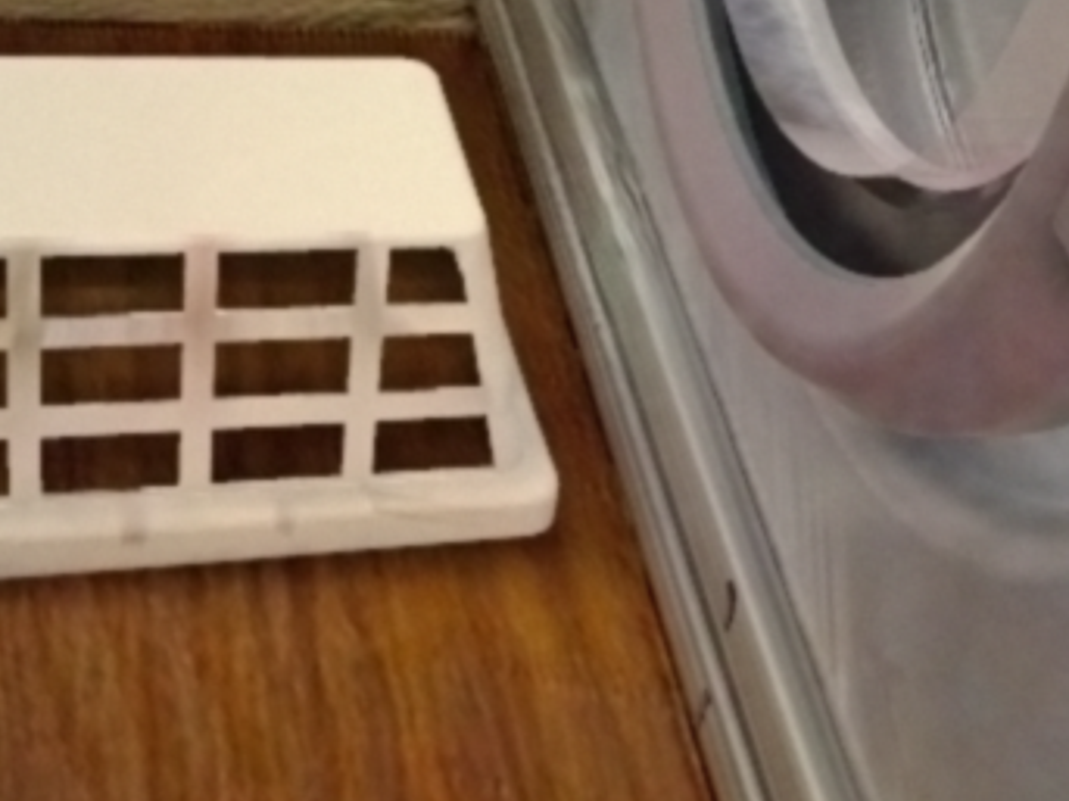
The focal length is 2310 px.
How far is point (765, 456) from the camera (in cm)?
42.5
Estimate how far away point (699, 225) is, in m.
0.386
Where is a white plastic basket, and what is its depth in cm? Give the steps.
Pixel: (341, 163)
Edge pixels: (145, 56), (174, 564)
Apparent size = √((174 - 145)² + (564 - 56)²) = 509 px
Physical size ≈ 10.1 cm
Depth = focal length × physical size / apparent size = 2310 × 10.1 / 509 = 45.8 cm
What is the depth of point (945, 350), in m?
0.291
